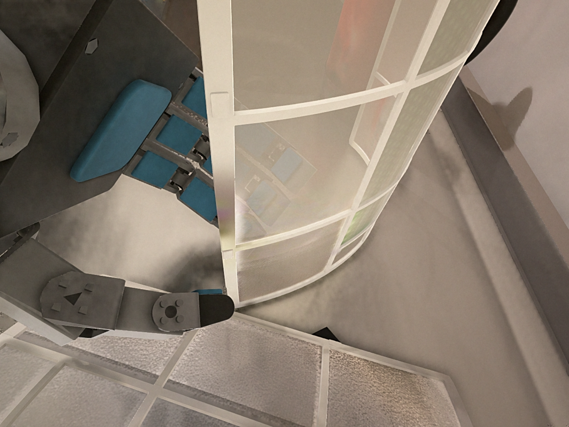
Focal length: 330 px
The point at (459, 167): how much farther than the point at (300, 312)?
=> 12.7 cm
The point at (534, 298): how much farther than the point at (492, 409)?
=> 5.4 cm
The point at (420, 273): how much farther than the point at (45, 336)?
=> 17.5 cm
